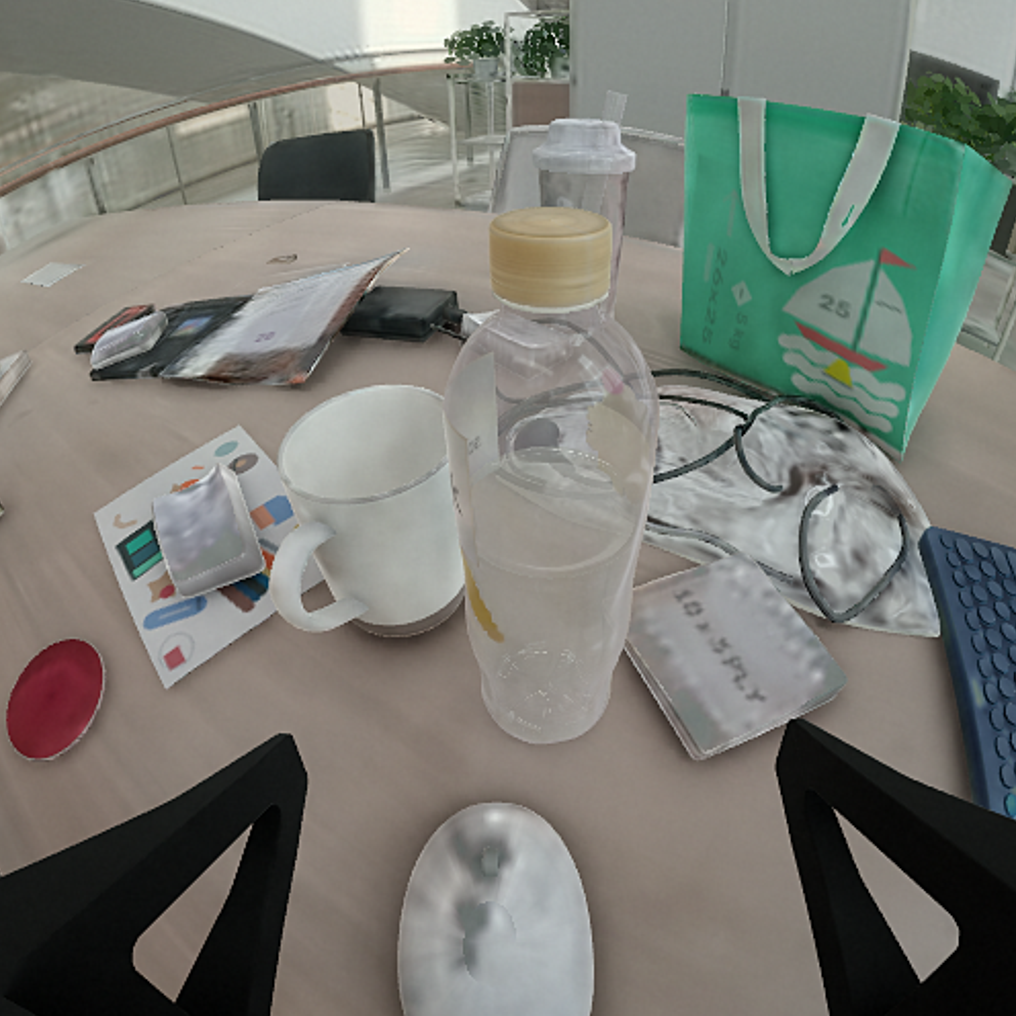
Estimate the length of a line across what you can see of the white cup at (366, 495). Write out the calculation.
True size ≈ 12.8 cm
Edges: (366, 387), (366, 630)
Size in the image = 630 − 387 = 243 px
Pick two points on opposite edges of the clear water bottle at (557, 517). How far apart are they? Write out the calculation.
True size ≈ 5.7 cm
Edges: (455, 517), (647, 517)
Size in the image = 647 − 455 = 192 px
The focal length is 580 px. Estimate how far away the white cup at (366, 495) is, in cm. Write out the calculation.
Depth = focal length × true size ÷ size in the image = 580 × 12.8 ÷ 243 = 30.6 cm
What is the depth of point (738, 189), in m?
0.383
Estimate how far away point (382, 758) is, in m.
0.261
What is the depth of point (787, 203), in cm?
35.3
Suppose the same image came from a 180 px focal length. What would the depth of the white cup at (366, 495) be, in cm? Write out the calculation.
Depth = focal length × true size ÷ size in the image = 180 × 12.8 ÷ 243 = 9.5 cm
